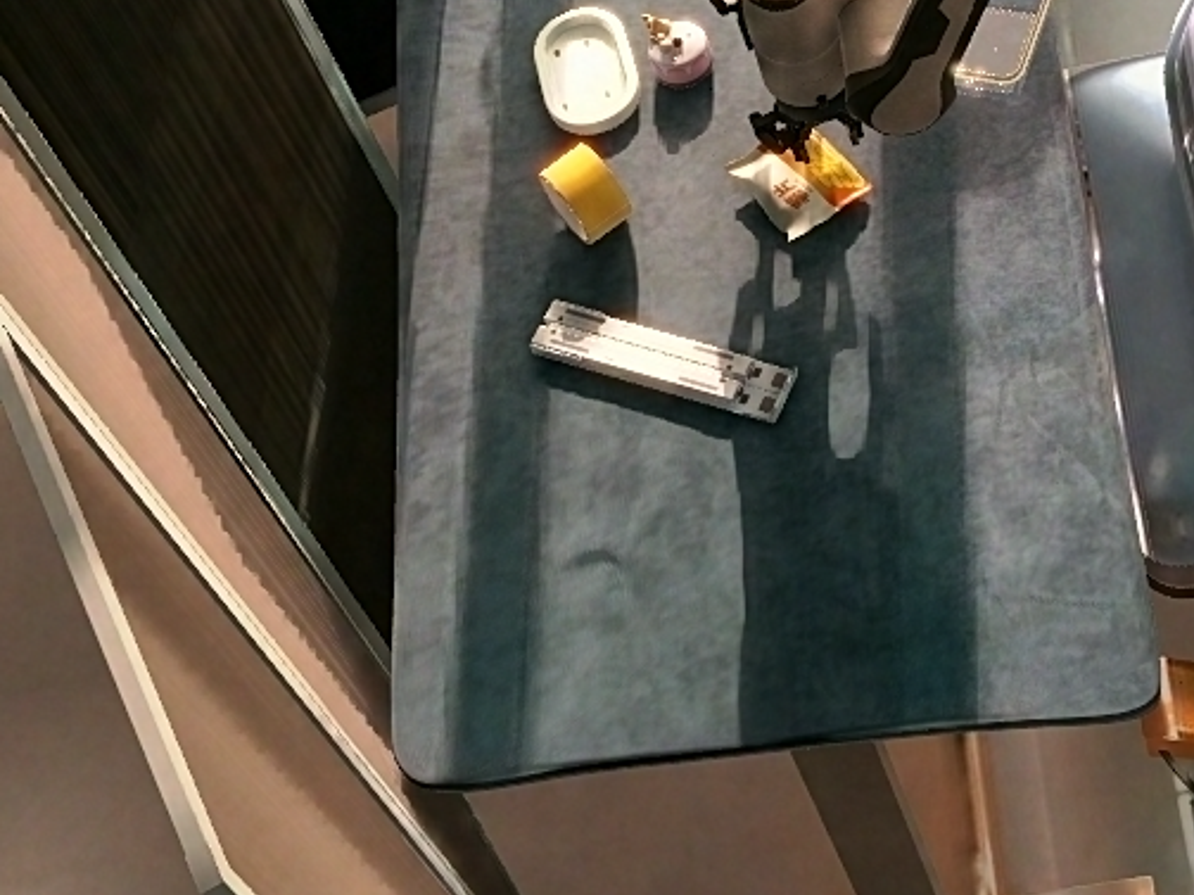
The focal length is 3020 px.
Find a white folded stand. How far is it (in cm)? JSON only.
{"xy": [729, 388], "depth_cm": 295.9}
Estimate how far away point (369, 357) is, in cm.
346.9
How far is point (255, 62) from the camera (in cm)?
316.6
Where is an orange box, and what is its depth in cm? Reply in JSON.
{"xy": [1190, 711], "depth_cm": 342.8}
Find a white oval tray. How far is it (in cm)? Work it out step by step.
Location: (580, 53)
Edge pixels: (541, 84), (630, 58)
Size in the image = √((630 - 541)² + (84 - 58)²) = 93 px
True size ≈ 10.0 cm
Depth = focal length × true size / size in the image = 3020 × 10.0 / 93 = 324.7 cm
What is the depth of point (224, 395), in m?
3.064
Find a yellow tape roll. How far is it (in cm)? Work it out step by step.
Location: (570, 181)
Edge pixels: (560, 159), (611, 230)
Size in the image = √((611 - 560)² + (230 - 159)²) = 87 px
True size ≈ 9.0 cm
Depth = focal length × true size / size in the image = 3020 × 9.0 / 87 = 312.4 cm
